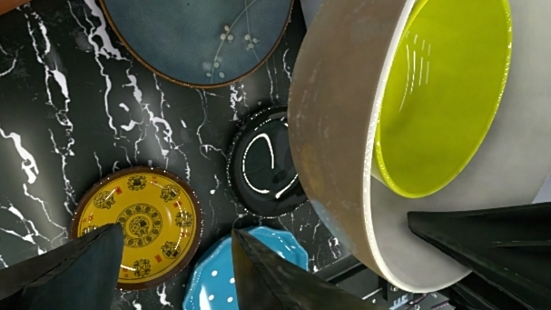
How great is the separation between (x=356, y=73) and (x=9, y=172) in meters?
0.32

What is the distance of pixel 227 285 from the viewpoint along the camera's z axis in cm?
41.7

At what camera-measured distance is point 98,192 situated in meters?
0.29

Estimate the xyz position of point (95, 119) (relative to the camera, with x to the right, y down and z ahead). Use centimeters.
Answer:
(-18.9, -3.8, 28.9)

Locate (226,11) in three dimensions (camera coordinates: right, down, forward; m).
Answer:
(-0.060, -0.158, 0.345)

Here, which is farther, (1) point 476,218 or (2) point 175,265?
(2) point 175,265

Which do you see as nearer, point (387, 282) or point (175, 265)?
point (175, 265)

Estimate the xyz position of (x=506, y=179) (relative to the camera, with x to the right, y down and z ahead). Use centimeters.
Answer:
(13.7, 1.7, 23.5)

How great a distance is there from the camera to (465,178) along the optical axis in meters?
0.24

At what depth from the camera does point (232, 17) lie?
35.0 cm

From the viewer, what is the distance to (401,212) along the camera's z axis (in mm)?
232

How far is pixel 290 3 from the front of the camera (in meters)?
0.37

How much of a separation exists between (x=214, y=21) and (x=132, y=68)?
10.5cm

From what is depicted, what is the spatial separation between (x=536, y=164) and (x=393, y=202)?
3.13 inches

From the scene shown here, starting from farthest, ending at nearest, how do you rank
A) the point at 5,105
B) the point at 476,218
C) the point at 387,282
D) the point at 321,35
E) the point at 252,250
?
the point at 387,282 → the point at 5,105 → the point at 476,218 → the point at 321,35 → the point at 252,250

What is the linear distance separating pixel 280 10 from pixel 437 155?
0.23m

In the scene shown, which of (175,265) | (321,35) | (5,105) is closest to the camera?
(321,35)

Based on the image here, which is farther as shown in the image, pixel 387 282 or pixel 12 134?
pixel 387 282

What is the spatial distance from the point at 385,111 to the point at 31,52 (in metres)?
0.30

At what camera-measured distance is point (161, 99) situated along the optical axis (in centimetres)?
32.6

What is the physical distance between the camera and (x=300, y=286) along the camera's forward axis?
6.2cm

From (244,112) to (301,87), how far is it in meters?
0.26

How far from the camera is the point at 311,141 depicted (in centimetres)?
13.2
